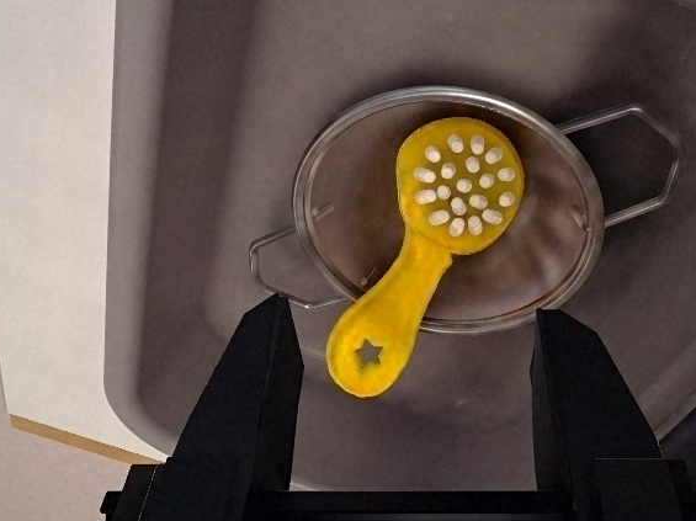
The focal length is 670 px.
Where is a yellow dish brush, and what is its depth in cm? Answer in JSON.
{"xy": [439, 207], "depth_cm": 21.5}
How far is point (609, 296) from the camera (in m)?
0.252
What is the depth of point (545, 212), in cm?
23.3
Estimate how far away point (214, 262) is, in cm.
27.1
